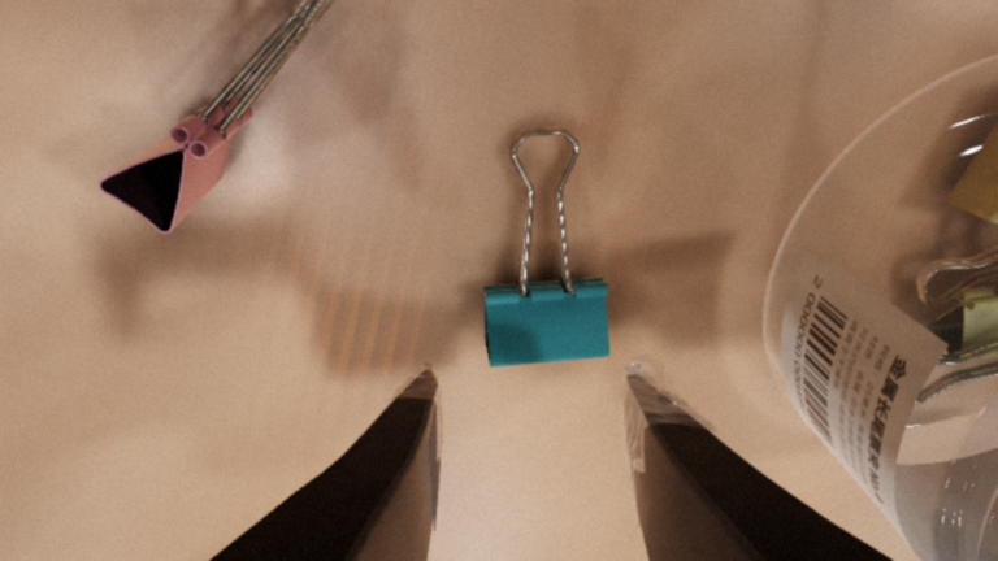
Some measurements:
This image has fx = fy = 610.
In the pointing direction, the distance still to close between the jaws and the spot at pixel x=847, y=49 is four centimetres.
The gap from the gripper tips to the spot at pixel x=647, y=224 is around five centimetres.
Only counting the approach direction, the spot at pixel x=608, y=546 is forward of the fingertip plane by four centimetres.
